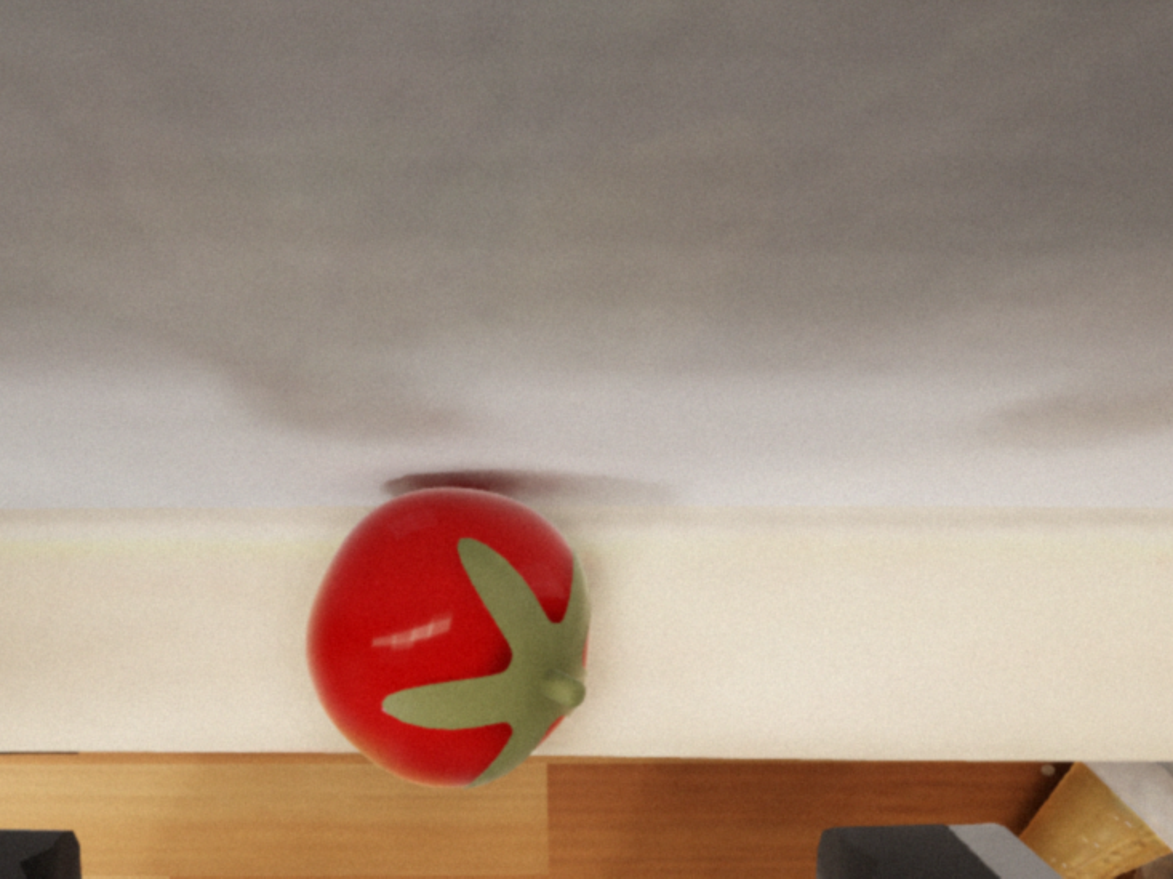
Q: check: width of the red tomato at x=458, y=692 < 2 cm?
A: No.
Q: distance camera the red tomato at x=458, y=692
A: Roughly 12.9 cm.
